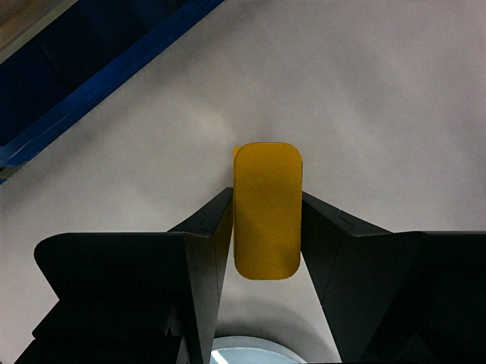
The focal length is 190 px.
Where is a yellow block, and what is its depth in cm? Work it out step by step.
Position in the image: (256, 221)
Endpoints: (267, 142), (267, 280)
Apparent span = 280 - 142 = 138 px
Actual span: about 6.0 cm
Depth = focal length * actual span / apparent span = 190 * 6.0 / 138 = 8.3 cm
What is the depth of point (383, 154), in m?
0.159
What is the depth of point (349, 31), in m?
0.153
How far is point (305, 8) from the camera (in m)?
0.151
